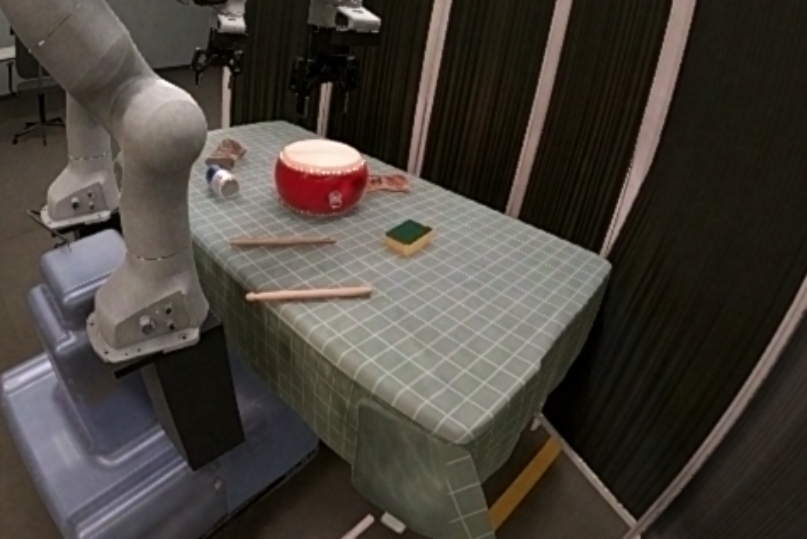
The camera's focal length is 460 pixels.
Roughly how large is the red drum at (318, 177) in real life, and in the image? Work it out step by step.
Actual size ≈ 23.5 cm
Edge pixels: (273, 177), (368, 177)
Apparent size = 368 - 273 = 95 px
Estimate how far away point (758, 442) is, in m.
0.720
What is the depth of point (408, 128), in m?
1.827
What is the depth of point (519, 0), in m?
1.433
